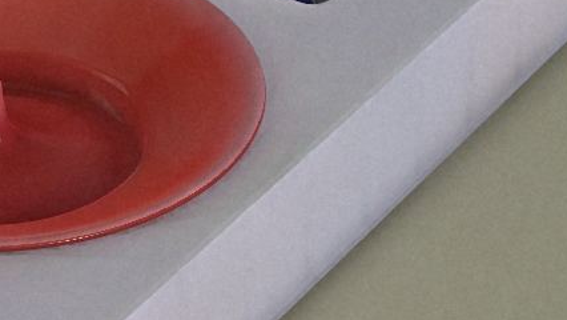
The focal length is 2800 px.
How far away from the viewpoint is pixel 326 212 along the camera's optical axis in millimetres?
518

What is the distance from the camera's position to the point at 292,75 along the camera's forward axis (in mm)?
526

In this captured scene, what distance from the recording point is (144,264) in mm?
476

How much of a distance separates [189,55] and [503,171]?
0.068 m

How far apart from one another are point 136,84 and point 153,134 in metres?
0.017

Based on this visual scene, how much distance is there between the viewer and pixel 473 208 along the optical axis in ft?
1.784

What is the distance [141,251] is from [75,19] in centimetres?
8.6

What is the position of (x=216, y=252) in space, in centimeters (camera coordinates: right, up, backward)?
(-1.2, -1.6, -48.4)

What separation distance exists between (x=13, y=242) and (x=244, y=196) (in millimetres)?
43

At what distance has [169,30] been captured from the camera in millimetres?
543

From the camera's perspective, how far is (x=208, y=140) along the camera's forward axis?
0.513 m

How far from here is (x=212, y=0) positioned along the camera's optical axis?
1.796ft

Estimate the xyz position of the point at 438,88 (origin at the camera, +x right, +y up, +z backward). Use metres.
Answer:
(0.030, 0.014, -0.545)

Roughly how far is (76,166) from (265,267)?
0.045 meters

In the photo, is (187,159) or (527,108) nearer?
(187,159)

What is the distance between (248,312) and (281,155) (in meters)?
0.029

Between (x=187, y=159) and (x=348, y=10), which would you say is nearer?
(x=187, y=159)

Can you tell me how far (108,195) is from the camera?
507mm

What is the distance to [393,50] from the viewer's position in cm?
53.5

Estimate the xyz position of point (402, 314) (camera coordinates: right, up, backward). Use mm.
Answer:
(22, -28, -515)
